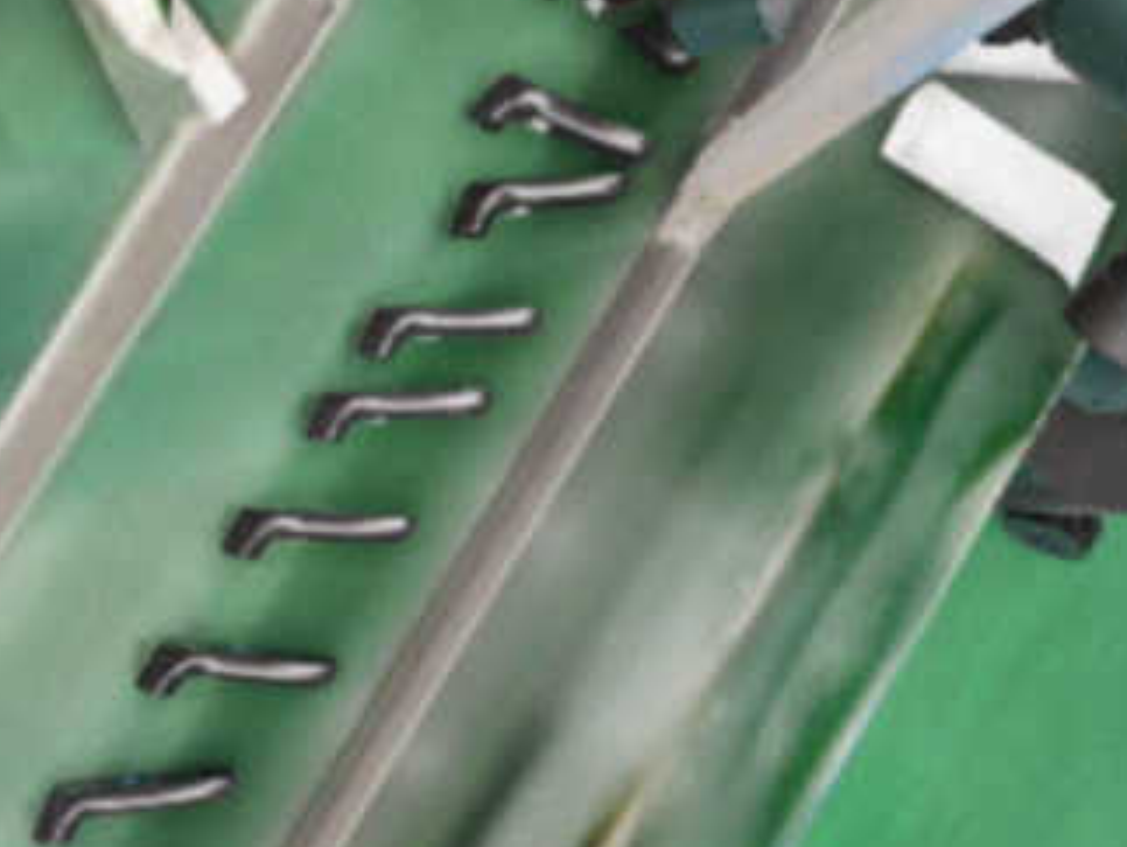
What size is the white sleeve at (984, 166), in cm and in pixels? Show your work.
True size ≈ 20.9 cm
Opposite edges: (903, 110), (1095, 243)
Size in the image = √((1095 − 903)² + (243 − 110)²) = 234 px
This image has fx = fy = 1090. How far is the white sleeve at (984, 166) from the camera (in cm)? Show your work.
Depth = focal length × true size / size in the image = 1090 × 20.9 / 234 = 97.4 cm
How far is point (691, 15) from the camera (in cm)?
80.6
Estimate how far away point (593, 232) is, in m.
0.926
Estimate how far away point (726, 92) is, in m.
0.942
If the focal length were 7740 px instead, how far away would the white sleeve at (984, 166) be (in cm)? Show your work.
Depth = focal length × true size / size in the image = 7740 × 20.9 / 234 = 691.3 cm
